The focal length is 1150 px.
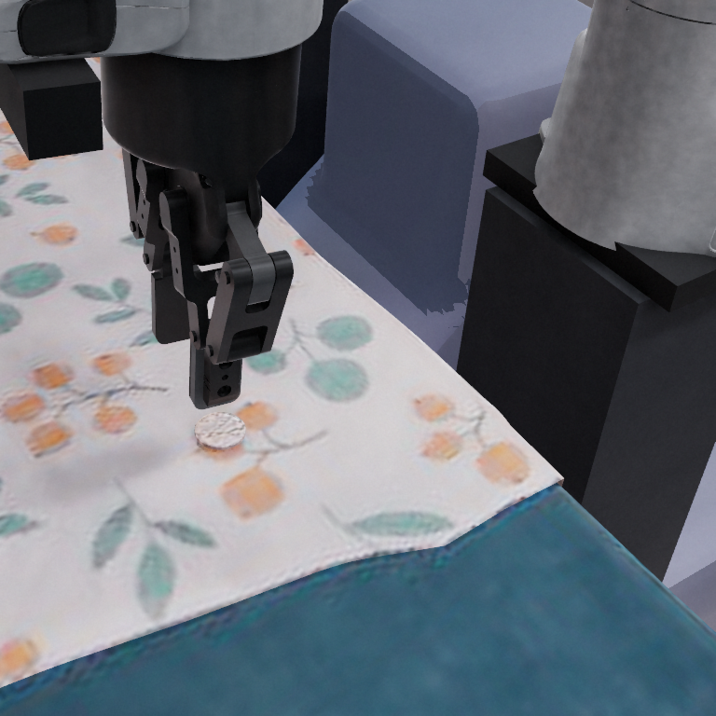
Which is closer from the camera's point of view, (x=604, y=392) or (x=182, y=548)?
(x=182, y=548)

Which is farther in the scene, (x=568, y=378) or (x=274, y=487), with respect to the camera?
(x=568, y=378)

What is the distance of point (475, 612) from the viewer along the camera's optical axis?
0.490m

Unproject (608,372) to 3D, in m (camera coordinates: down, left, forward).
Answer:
(0.009, -0.155, 0.711)

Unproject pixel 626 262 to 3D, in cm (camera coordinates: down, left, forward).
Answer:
(-5.7, -15.9, 67.9)

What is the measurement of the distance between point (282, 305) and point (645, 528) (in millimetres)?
514

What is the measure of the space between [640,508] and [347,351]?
1.094 feet

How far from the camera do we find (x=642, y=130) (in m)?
0.647

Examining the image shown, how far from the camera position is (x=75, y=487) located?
528mm

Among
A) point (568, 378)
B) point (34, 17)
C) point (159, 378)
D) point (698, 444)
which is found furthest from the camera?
point (698, 444)

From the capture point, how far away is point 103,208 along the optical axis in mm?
702

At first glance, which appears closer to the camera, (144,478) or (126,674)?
(126,674)

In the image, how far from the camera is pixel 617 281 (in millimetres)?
684

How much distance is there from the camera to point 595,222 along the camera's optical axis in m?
0.684

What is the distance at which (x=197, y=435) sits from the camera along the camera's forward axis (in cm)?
55.5

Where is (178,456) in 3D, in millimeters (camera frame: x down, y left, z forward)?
(47, 86, 547)

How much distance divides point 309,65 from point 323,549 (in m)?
0.672

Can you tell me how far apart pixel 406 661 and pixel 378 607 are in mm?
29

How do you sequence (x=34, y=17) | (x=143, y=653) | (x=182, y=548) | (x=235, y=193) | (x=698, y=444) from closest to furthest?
(x=34, y=17), (x=235, y=193), (x=143, y=653), (x=182, y=548), (x=698, y=444)

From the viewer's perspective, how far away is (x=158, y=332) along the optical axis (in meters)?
0.536

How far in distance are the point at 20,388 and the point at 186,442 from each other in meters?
0.093

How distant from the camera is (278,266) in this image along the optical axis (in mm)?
428

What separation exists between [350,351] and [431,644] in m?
0.189
